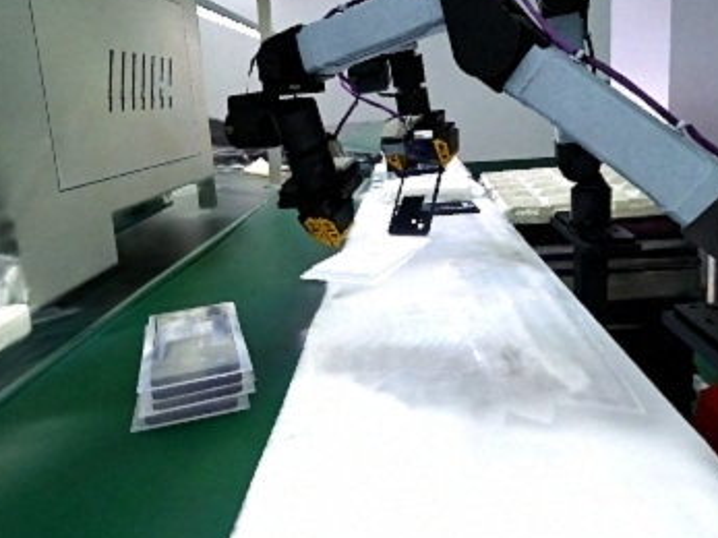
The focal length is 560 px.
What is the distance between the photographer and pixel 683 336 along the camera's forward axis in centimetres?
55.1

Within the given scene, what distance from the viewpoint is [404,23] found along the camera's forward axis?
21.03 inches

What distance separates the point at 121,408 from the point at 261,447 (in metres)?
0.151

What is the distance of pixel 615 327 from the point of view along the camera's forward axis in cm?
113.7

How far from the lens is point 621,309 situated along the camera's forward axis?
3.709 feet

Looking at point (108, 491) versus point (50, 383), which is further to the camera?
point (50, 383)

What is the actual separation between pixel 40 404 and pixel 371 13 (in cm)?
49.1

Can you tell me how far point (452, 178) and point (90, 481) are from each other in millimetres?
1055

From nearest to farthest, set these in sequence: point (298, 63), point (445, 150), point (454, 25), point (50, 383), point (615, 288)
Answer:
point (454, 25), point (50, 383), point (298, 63), point (445, 150), point (615, 288)

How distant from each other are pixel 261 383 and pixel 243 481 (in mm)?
132

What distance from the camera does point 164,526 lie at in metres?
0.363

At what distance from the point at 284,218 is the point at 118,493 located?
87.3 cm

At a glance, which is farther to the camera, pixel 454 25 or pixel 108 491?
pixel 454 25

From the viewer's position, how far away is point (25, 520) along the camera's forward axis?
0.376 m

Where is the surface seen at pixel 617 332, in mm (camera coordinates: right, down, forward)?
(514, 115, 1136)

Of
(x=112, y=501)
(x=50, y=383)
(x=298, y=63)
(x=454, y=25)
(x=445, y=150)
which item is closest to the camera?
(x=112, y=501)

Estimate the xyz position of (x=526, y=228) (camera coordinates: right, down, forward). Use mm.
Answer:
(334, -89, 1109)

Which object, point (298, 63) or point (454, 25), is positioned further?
point (298, 63)

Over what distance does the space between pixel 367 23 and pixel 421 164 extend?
1.489 ft

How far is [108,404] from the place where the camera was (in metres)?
0.507

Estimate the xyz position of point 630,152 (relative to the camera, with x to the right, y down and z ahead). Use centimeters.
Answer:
(23.1, -10.3, 46.8)

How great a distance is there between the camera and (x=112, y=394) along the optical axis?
1.721 feet

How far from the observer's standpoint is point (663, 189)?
1.516 feet
